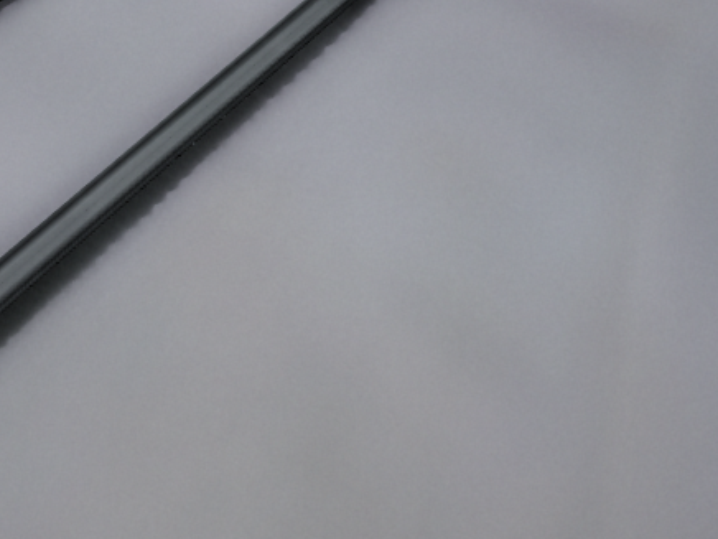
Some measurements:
In the real scene, the surface at (396, 4) and the surface at (560, 348) are separated by 11.7 centimeters, point to point.
In the real scene, the surface at (193, 154) and the surface at (117, 464) are separated by 8.6 centimeters, point to point.
In the real scene, the surface at (157, 228) and the surface at (46, 183) are separated by 3.2 centimeters, point to point.
From where the picture was taken, the surface at (280, 132) is about 25.2 centimeters away.
From the viewpoint of this photo, the surface at (560, 348) is 22.6 centimeters away.
The distance from the camera to the surface at (193, 154) is 24.7 centimeters.
From the viewpoint of this photo, the surface at (117, 464) is 20.4 centimeters away.
